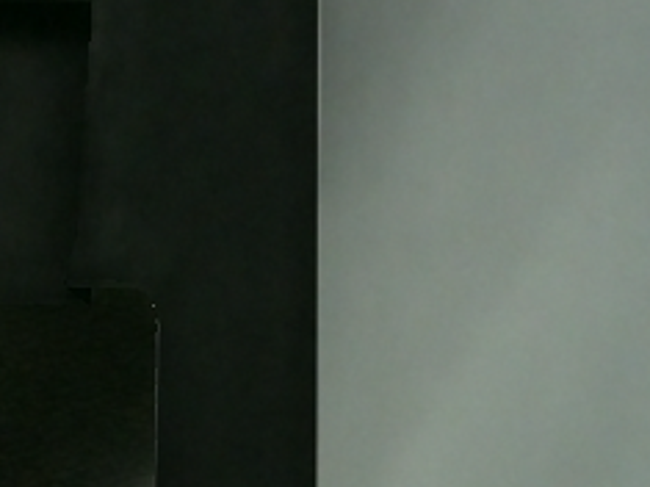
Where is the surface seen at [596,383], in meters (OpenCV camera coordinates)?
(0.038, 0.020, 0.261)

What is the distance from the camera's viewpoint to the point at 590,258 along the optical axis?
10.09 inches

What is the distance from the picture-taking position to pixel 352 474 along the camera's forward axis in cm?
26.4

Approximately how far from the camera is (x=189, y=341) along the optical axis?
111 millimetres

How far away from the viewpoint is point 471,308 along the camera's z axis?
0.26 meters

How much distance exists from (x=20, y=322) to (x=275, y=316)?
0.207 feet

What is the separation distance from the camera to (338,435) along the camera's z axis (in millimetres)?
262

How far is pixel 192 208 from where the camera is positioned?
11.4 centimetres

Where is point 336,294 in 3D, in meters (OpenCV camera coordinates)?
(0.001, 0.007, 0.256)

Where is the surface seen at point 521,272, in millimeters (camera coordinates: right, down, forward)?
(27, 4, 256)

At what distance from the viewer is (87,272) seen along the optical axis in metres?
0.11

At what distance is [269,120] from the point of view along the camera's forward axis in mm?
117

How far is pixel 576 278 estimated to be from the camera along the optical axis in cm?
25.7
